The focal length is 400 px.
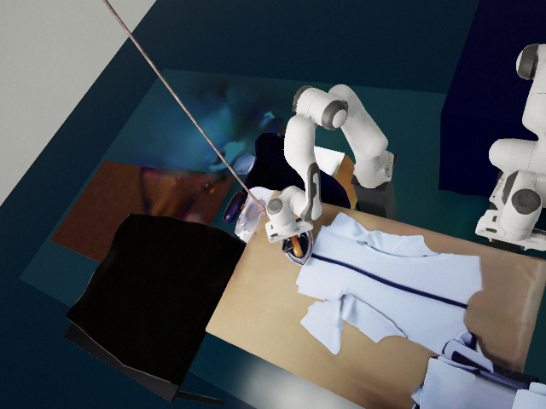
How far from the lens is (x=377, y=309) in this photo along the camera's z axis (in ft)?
5.42

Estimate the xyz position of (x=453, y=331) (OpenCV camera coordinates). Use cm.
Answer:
(68.0, 48.1, 152.5)

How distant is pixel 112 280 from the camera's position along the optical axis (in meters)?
2.23

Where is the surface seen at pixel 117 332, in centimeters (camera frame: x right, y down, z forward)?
(-79.9, 65.9, 207.6)

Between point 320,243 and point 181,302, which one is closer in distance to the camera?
point 320,243

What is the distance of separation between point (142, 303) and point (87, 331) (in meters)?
0.33

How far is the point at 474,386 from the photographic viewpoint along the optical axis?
1282 millimetres

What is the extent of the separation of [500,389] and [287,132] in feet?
3.40

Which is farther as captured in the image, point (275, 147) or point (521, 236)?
point (275, 147)

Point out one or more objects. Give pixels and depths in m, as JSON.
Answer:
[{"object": "white shirt", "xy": [416, 302], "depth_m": 1.620}]

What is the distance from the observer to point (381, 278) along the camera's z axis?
1712mm

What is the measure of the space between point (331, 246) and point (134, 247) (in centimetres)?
115.4

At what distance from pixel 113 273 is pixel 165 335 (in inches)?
20.79

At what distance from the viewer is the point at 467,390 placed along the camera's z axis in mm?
1308

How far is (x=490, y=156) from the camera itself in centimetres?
144.9

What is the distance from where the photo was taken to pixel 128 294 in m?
2.17

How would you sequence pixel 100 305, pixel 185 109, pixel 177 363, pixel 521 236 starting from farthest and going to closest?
pixel 100 305 → pixel 177 363 → pixel 185 109 → pixel 521 236

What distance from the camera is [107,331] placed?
2.10 m
